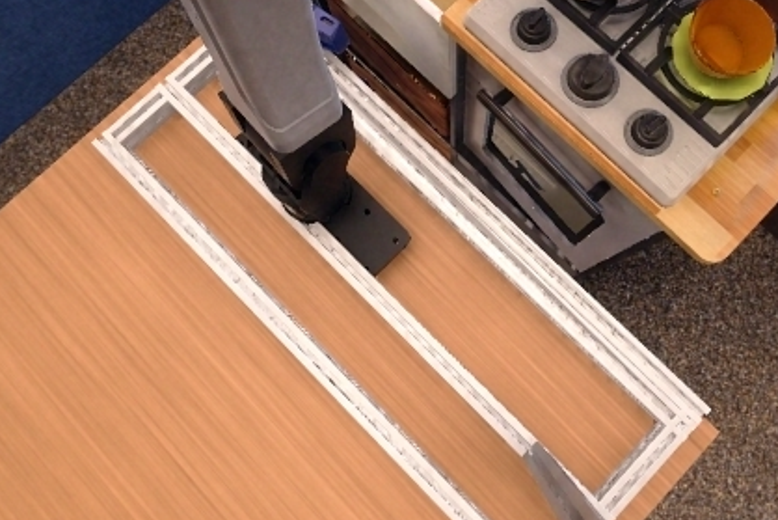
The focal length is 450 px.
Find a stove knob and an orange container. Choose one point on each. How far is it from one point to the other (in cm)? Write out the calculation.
Stove knob: at (583, 82), depth: about 44.0 cm
Orange container: at (747, 27), depth: about 43.0 cm
Gap across the image: about 16.0 cm
Depth gap = 44.0 - 43.0 = 1.0 cm
Straight-line distance = sqrt(gap across the image^2 + depth gap^2) = sqrt(16.0^2 + 1.0^2) = 16.0 cm
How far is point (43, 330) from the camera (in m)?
0.442
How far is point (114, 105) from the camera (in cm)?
103.7
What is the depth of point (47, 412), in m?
0.432
